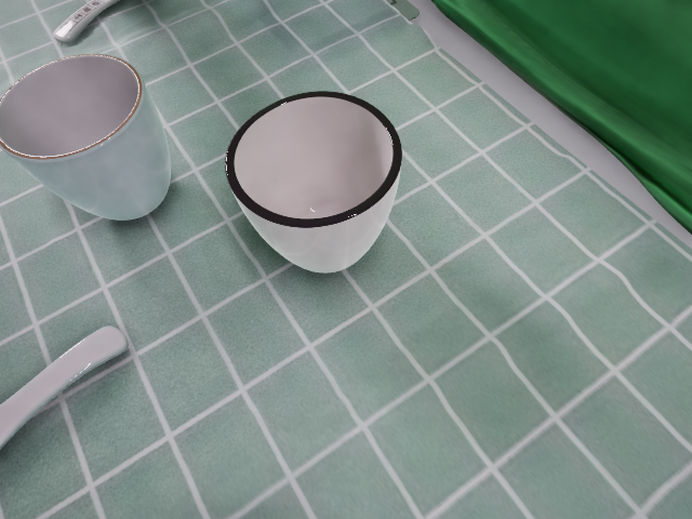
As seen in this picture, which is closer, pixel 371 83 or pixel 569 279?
pixel 569 279

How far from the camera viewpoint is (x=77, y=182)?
22.4 cm

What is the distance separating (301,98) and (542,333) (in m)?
0.165

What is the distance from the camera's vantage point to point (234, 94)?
33.2 cm

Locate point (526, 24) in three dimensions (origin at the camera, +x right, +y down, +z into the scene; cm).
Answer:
(11.6, -15.1, 30.2)

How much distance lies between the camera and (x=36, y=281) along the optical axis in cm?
26.6

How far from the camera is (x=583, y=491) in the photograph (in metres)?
0.202

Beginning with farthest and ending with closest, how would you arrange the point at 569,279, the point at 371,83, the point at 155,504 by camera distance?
the point at 371,83, the point at 569,279, the point at 155,504

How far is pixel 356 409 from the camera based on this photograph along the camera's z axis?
8.74 inches

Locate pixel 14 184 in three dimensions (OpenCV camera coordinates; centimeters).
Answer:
(-21.3, -4.8, 30.2)

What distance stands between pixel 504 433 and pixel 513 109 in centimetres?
20.7

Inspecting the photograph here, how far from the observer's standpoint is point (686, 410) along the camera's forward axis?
0.216 m

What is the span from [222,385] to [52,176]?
12.7cm

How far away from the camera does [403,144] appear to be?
0.991ft

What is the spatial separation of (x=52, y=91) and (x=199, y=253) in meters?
0.114

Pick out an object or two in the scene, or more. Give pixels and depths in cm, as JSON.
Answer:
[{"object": "plain white spoon", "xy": [62, 373], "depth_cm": 22.4}, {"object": "white cup", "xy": [311, 155], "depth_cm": 24.9}]

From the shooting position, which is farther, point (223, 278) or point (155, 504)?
point (223, 278)

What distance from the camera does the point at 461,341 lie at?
236 millimetres
